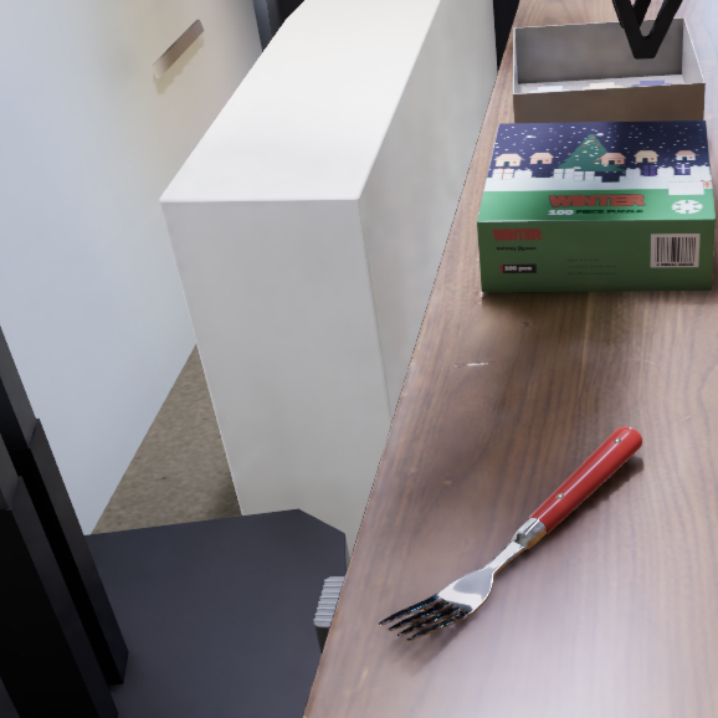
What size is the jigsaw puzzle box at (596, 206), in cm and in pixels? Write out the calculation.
Physical size ≈ 15.5 cm
Endpoints: (479, 208), (714, 205)
Apparent size = √((714 - 479)² + (208 - 205)²) = 235 px
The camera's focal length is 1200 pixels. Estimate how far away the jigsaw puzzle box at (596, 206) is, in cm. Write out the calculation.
Depth = focal length × physical size / apparent size = 1200 × 15.5 / 235 = 79.1 cm
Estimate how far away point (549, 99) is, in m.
0.953
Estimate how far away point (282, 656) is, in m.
1.414
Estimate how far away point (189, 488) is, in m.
2.073
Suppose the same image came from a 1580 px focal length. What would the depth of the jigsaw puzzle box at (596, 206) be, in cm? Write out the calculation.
Depth = focal length × physical size / apparent size = 1580 × 15.5 / 235 = 104.2 cm
